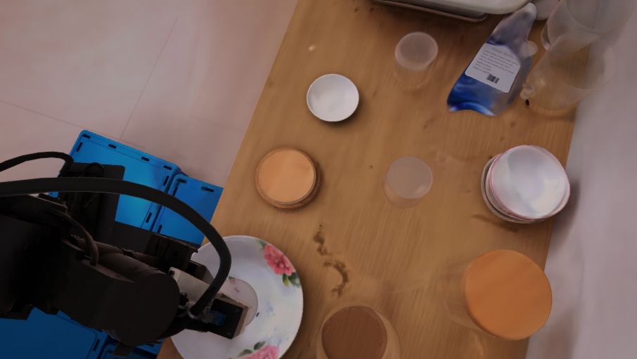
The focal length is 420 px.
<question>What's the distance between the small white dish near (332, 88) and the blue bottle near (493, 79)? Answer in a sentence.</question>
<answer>From the small white dish near (332, 88) to the blue bottle near (493, 79) it is 26.3 centimetres.</answer>
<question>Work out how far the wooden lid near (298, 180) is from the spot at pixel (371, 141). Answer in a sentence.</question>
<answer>Going straight from the wooden lid near (298, 180) to the spot at pixel (371, 141) covers 14.1 centimetres.</answer>
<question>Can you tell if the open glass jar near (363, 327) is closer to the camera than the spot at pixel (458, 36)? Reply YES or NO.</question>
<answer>YES.</answer>
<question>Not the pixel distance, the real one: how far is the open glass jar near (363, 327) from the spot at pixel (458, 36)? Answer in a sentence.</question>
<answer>Measured point to point, the open glass jar near (363, 327) and the spot at pixel (458, 36) are 52.2 centimetres apart.</answer>
